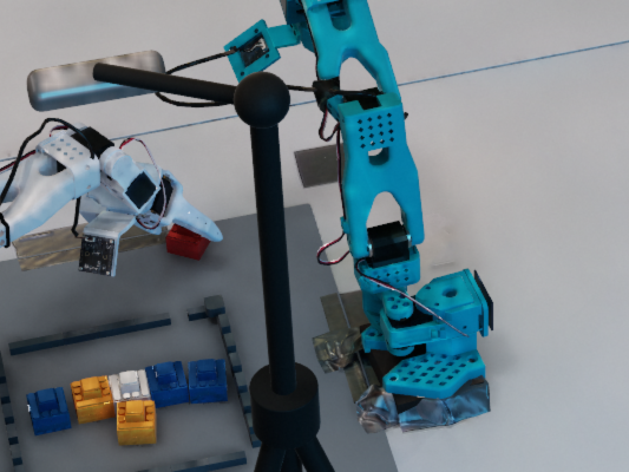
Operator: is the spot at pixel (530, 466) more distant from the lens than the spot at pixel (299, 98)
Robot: no
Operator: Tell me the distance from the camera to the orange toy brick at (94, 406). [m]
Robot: 2.32 meters
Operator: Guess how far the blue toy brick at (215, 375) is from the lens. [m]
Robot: 2.33 meters
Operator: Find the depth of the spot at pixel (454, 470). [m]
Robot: 2.28 meters
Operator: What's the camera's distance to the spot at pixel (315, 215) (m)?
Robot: 2.51 meters
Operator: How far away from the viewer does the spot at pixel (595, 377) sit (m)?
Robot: 2.35 meters
